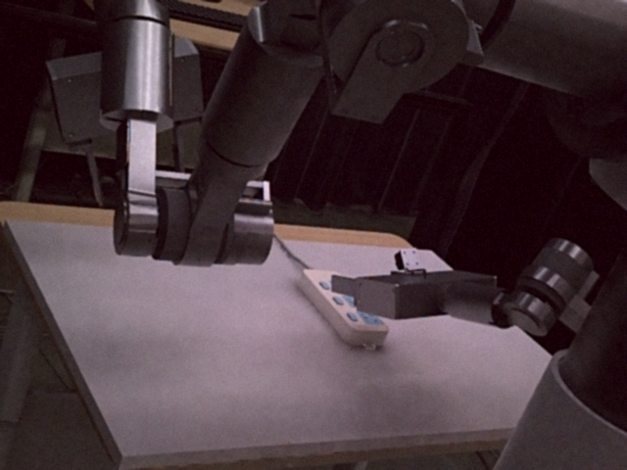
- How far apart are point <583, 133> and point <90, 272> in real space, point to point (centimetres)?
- Approximately 75.0 cm.
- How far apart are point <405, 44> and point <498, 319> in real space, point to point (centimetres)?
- Approximately 60.8 cm.
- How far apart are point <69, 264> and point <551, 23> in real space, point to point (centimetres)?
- Approximately 82.0 cm.
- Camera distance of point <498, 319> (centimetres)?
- Approximately 110.7 cm.
